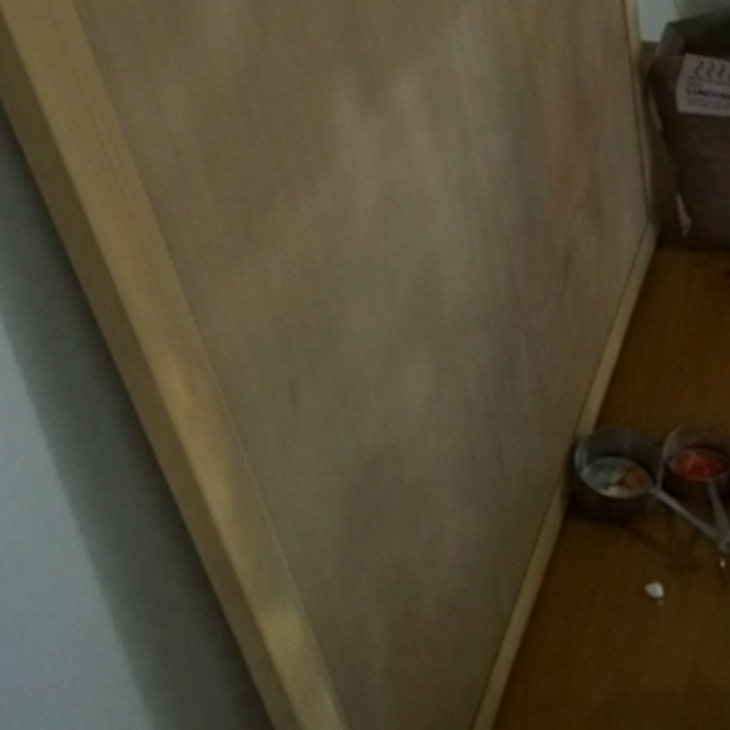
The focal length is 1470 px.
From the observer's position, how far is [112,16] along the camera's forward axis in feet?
2.125

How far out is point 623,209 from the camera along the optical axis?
1.538 metres

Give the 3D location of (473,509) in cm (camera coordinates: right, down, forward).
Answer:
(8.6, 11.4, 117.1)

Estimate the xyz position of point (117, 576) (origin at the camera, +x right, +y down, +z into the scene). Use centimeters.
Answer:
(-13.9, 11.8, 83.2)

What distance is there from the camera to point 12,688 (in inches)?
29.28

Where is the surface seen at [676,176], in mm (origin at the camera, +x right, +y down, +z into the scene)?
(341, -207, 1608)

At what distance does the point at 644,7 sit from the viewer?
208.5 cm

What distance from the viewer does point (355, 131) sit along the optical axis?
2.948 ft

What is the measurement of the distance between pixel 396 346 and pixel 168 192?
1.037 feet

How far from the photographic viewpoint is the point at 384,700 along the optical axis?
102.8 centimetres

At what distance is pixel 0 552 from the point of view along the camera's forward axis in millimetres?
714

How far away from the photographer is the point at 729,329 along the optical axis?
156.8cm

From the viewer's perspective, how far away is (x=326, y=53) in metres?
0.851
